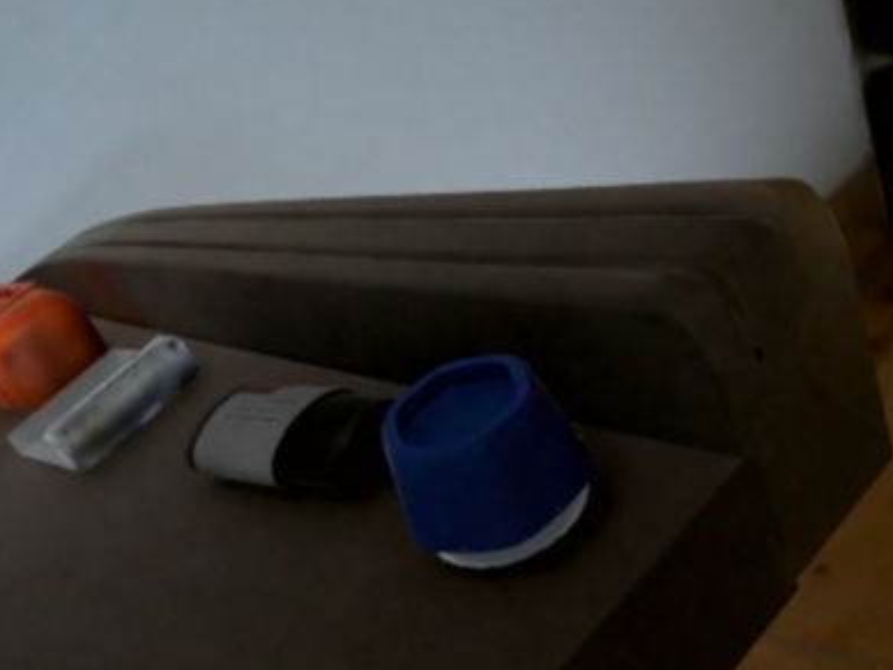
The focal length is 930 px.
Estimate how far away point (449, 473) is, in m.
0.136
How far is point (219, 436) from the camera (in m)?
0.205
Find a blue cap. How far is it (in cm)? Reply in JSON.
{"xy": [468, 505], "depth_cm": 13.7}
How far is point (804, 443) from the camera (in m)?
0.153
